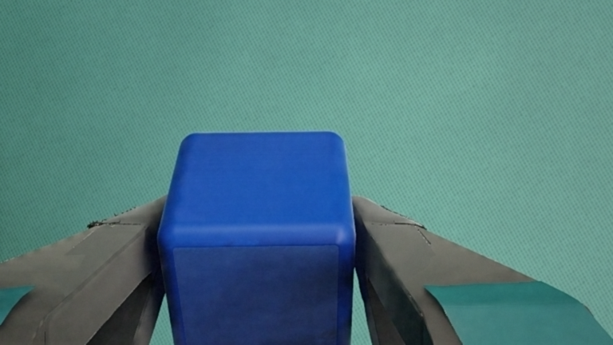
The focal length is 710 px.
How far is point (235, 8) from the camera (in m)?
0.334
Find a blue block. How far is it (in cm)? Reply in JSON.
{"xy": [288, 276], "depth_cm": 14.2}
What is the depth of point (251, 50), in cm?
33.2
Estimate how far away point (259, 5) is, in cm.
33.3
